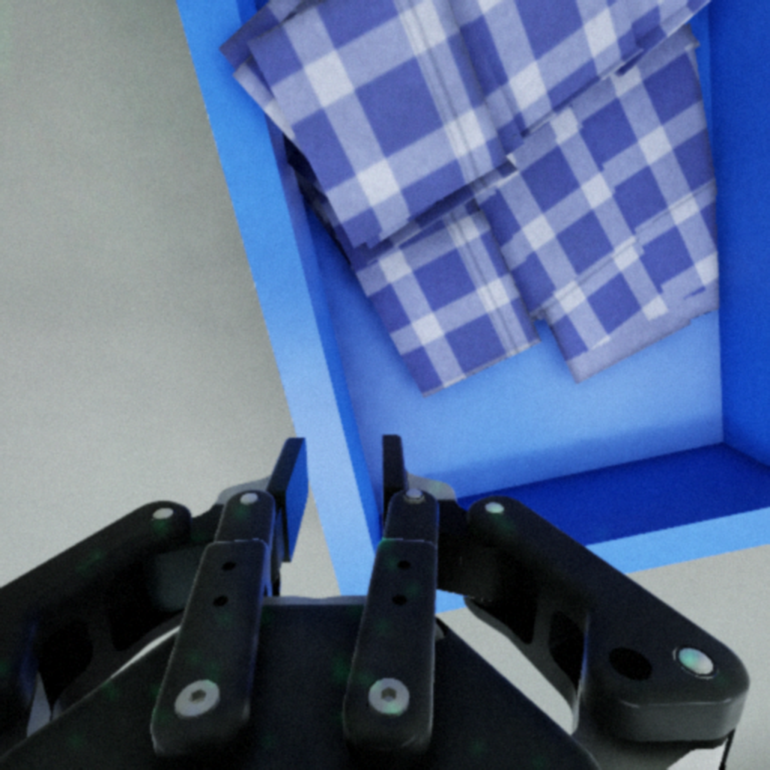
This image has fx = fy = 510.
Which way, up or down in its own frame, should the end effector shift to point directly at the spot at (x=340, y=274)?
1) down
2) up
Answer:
2) up
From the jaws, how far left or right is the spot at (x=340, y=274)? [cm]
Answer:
Left 1.1 centimeters
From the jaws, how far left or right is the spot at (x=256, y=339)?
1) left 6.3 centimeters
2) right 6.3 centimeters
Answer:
1) left 6.3 centimeters
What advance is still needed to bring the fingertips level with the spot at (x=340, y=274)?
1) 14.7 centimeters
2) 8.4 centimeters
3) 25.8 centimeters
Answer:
1) 14.7 centimeters
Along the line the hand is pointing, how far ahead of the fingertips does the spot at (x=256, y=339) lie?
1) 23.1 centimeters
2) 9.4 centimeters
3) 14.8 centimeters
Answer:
3) 14.8 centimeters
